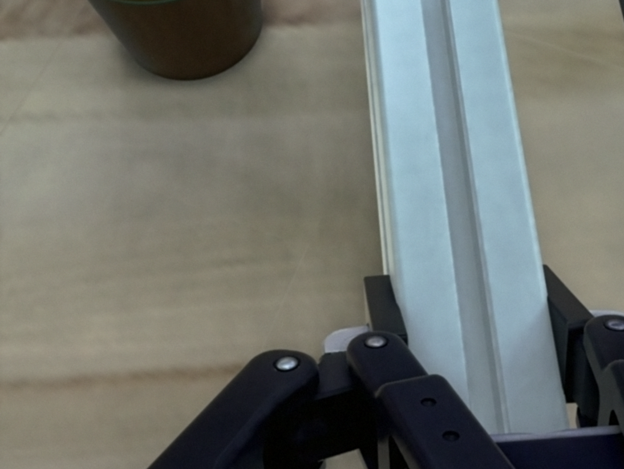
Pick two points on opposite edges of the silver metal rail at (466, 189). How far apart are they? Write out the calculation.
Real size ≈ 4.4 cm
Opposite edges: (377, 204), (528, 179)
Size in pixels = sqrt((528 - 377)^2 + (204 - 179)^2) = 153 px
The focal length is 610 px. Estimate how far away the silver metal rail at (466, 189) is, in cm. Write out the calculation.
Distance from the camera = focal length * real size / size in pixels = 610 * 4.4 / 153 = 17.5 cm
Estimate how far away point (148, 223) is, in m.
0.225
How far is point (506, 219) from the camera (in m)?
0.153
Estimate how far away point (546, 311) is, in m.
0.146
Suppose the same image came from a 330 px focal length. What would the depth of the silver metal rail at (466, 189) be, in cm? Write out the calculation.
Distance from the camera = focal length * real size / size in pixels = 330 * 4.4 / 153 = 9.5 cm
